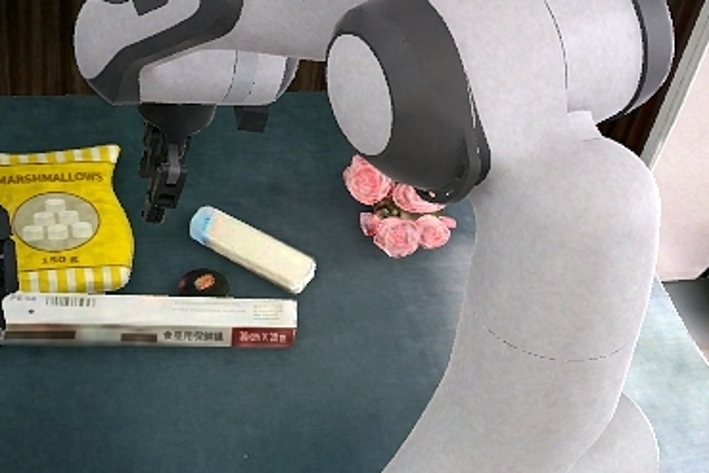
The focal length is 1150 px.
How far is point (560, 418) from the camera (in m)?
0.687
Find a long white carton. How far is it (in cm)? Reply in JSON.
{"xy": [181, 318], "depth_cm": 125.9}
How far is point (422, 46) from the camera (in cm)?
59.0
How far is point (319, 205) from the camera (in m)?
1.490
